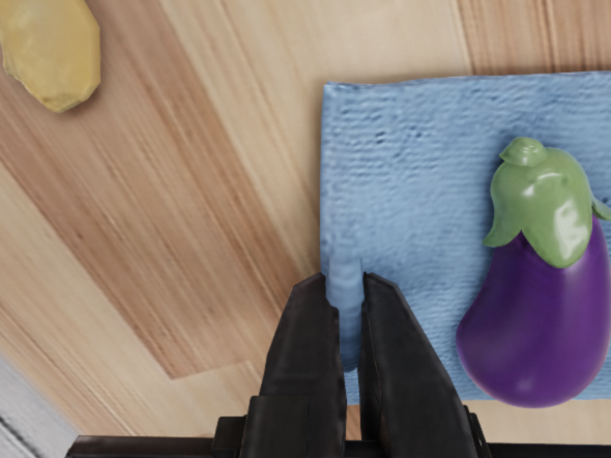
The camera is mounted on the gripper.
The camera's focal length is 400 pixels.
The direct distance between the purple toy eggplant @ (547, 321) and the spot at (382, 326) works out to 42 mm.
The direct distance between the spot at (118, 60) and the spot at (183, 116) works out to 19 mm.
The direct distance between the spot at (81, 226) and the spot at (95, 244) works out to 7 mm.
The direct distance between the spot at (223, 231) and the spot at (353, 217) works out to 40 mm.
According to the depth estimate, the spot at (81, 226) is 118 mm from the camera.
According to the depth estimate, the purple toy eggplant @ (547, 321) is 96 mm from the camera.
